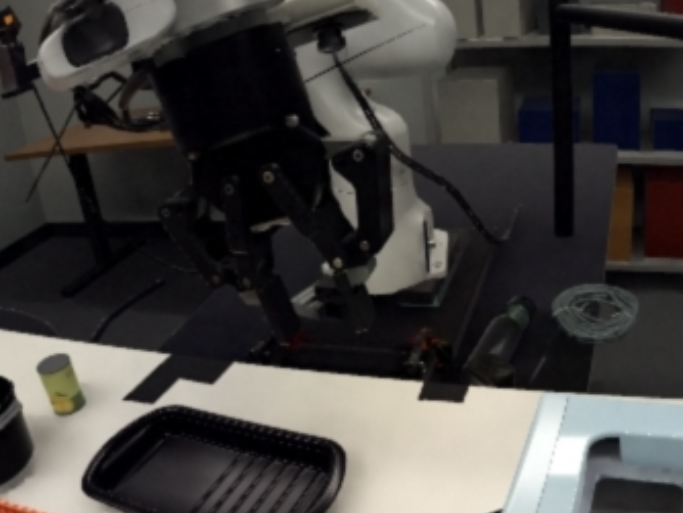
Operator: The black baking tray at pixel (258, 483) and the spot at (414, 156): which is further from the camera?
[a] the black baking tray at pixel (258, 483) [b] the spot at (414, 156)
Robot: b
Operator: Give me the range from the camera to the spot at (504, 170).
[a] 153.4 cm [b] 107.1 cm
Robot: a
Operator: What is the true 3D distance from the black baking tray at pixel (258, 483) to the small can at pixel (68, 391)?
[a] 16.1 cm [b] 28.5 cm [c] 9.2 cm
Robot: b
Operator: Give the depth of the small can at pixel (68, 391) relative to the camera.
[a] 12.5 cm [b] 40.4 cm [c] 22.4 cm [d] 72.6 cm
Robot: d
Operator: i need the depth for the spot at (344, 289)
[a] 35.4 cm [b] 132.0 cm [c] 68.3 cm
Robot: a
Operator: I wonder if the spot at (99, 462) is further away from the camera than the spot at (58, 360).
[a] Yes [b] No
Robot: b
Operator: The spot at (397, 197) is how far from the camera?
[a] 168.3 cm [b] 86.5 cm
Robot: b
